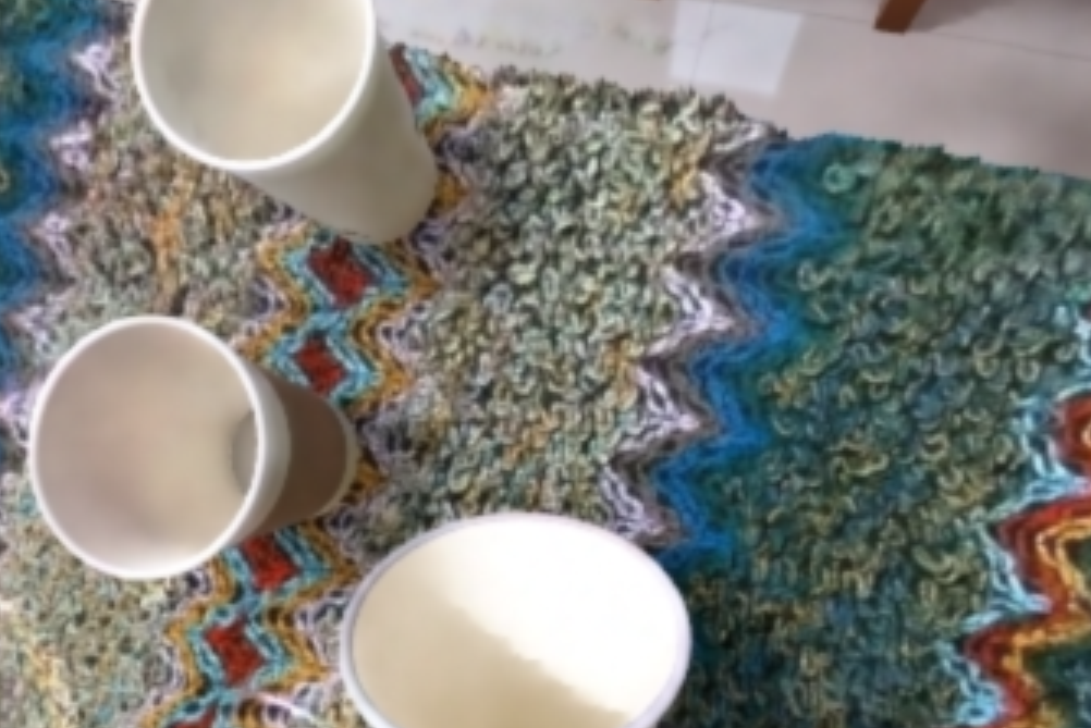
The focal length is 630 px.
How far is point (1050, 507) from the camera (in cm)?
22.6
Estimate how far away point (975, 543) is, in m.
0.226
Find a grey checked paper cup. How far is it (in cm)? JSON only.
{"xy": [556, 723], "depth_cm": 19.5}
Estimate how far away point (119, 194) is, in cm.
27.7
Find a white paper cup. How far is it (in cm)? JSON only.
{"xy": [282, 4], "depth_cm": 20.6}
